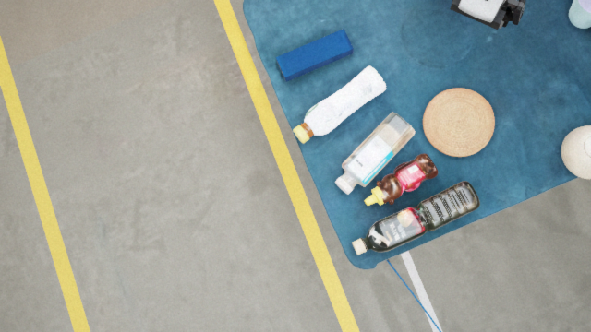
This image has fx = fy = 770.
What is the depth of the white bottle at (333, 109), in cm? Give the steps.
Physical size ≈ 20.1 cm
Edges: (305, 131), (380, 75)
Size in the image = √((380 - 305)² + (131 - 75)²) = 94 px
Distance = focal length × physical size / size in the image = 770 × 20.1 / 94 = 164.6 cm
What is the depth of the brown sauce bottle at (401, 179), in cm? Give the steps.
Physical size ≈ 12.6 cm
Edges: (382, 192), (432, 161)
Size in the image = √((432 - 382)² + (192 - 161)²) = 59 px
Distance = focal length × physical size / size in the image = 770 × 12.6 / 59 = 164.4 cm
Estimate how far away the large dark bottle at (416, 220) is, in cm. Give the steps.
Physical size ≈ 25.5 cm
Edges: (364, 245), (476, 192)
Size in the image = √((476 - 364)² + (245 - 192)²) = 124 px
Distance = focal length × physical size / size in the image = 770 × 25.5 / 124 = 158.3 cm
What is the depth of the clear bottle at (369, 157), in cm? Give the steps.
Physical size ≈ 18.2 cm
Edges: (347, 182), (405, 120)
Size in the image = √((405 - 347)² + (182 - 120)²) = 85 px
Distance = focal length × physical size / size in the image = 770 × 18.2 / 85 = 164.9 cm
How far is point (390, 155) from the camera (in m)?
1.637
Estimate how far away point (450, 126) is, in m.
1.675
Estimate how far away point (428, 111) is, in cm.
168.7
